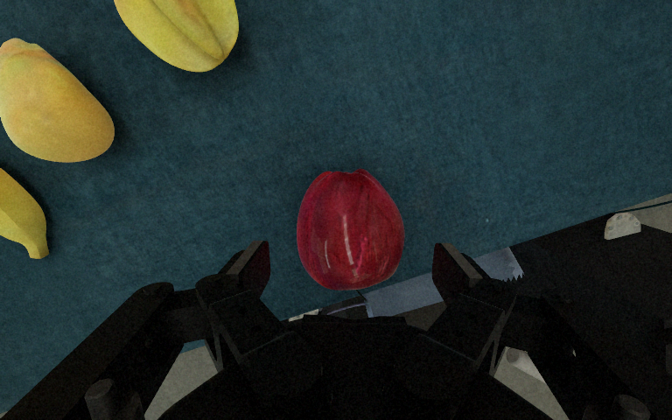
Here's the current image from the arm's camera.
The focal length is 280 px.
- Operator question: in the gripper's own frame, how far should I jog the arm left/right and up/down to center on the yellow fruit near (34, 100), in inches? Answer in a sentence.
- It's 7.5 inches to the left and 3.2 inches up in the gripper's frame.
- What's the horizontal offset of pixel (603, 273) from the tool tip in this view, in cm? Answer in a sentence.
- The lateral offset of pixel (603, 273) from the gripper fingertips is 31.8 centimetres to the right.
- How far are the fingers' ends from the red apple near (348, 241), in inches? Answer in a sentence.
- Measured from the fingertips, the red apple near (348, 241) is 0.8 inches away.
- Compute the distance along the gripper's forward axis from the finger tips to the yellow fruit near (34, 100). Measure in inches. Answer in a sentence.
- Moving straight along its axis, the tool tip reaches the level of the yellow fruit near (34, 100) after 1.4 inches.
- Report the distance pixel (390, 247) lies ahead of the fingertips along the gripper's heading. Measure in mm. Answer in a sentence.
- The approach-axis offset between the TCP and pixel (390, 247) is 30 millimetres.
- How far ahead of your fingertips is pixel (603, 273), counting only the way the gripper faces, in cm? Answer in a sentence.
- Only counting the approach direction, pixel (603, 273) is forward of the fingertip plane by 18.3 centimetres.
